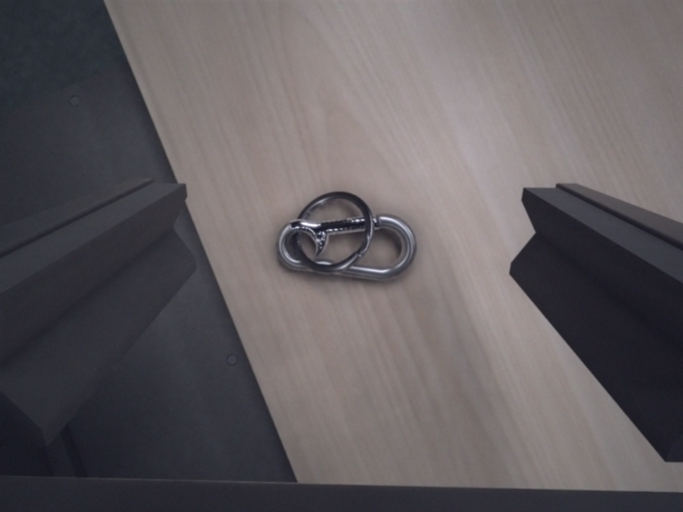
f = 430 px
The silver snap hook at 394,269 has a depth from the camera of 0.148 metres.
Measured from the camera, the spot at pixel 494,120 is 0.155 metres away.
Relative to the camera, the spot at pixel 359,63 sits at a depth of 0.158 metres.
